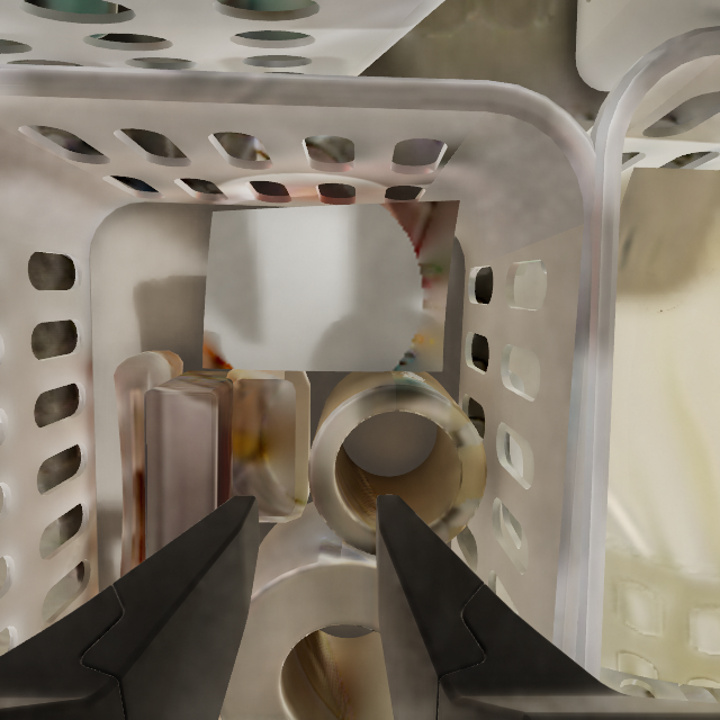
Operator: Compare the spot at <95, 557> with the small beige tape roll at <460, 469>: which one is closer to the camera?
Robot: small beige tape roll at <460, 469>
Operator: Compare the spot at <244, 101> with the white packet at <345, 276>: which one is closer to the camera?
Robot: spot at <244, 101>
Operator: Compare the spot at <5, 180> with the spot at <617, 465>: which one is closer to the camera?
Robot: spot at <5, 180>
Operator: Compare the spot at <137, 681> with the spot at <446, 245>: which one is closer to the camera?
Robot: spot at <137, 681>
Operator: How far away from the viewer does the spot at <80, 208> sit? Use centimeters. Number only.
Robot: 14.9
